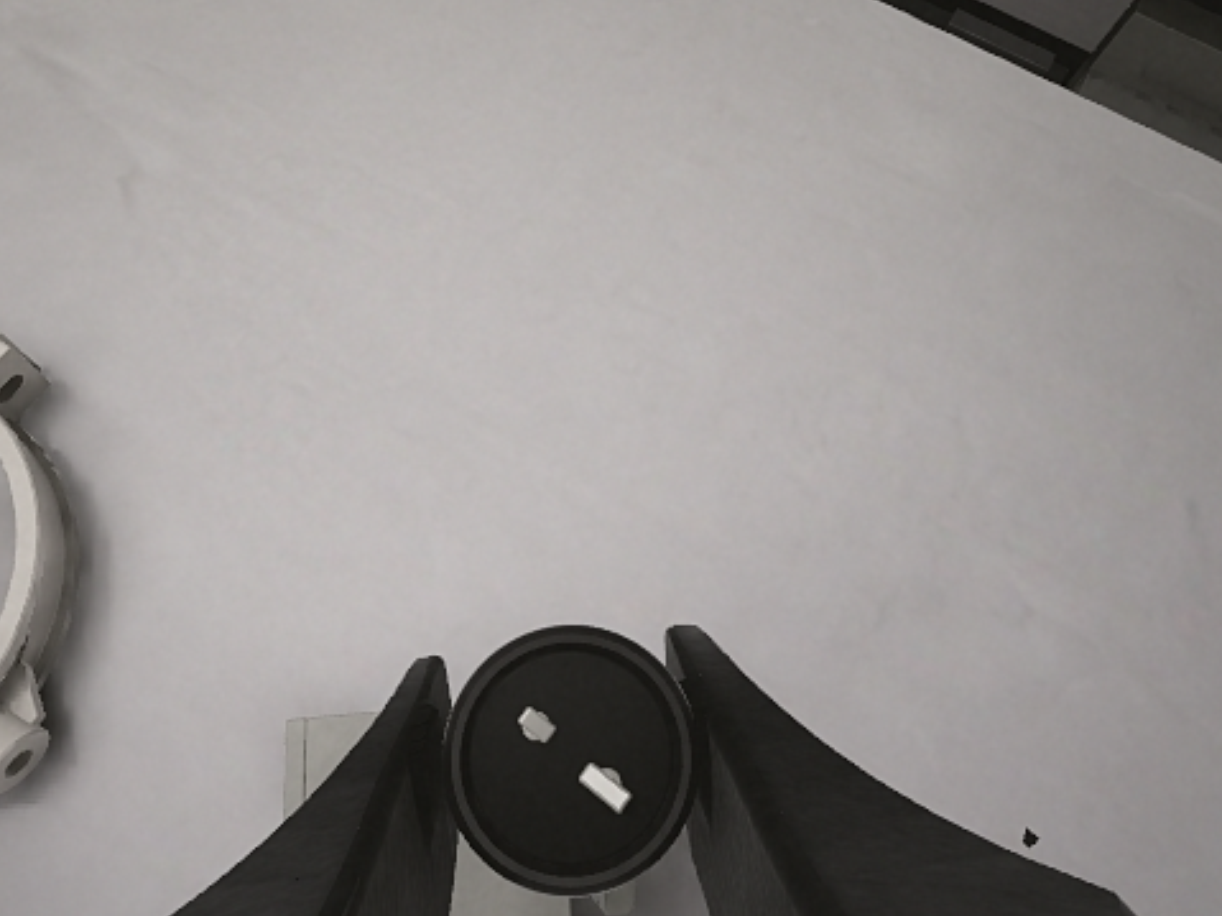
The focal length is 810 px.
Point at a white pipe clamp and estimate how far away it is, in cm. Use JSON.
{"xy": [29, 636], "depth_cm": 18.9}
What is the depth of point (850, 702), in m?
0.213
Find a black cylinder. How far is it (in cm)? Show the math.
Location: (582, 736)
Edges: (571, 625), (571, 897)
Size in pixels = 897 - 625 = 272 px
Physical size ≈ 2.8 cm
Depth = focal length × physical size / size in pixels = 810 × 2.8 / 272 = 8.3 cm
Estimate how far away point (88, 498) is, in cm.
21.3
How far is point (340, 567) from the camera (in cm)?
21.3
